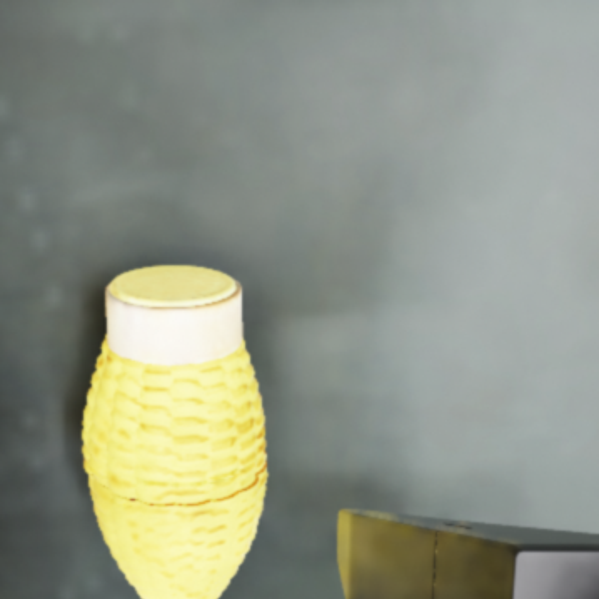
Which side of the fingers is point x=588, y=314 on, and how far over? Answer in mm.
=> It's 92 mm right.
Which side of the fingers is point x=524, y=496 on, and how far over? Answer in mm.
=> It's 85 mm right.
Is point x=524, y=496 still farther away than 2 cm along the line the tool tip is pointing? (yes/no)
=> Yes
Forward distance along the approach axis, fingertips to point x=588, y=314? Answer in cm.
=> About 2.9 cm, forward only.
